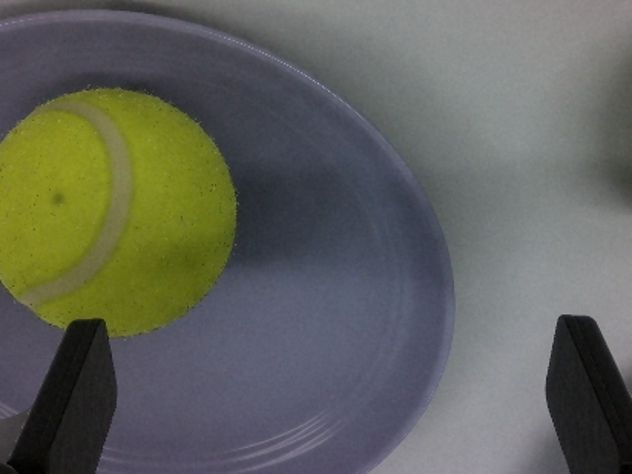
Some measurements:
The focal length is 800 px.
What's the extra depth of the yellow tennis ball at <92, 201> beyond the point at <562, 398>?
About 37 mm
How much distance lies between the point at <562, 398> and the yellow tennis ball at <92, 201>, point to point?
About 111 mm
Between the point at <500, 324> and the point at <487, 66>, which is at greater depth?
The point at <500, 324>
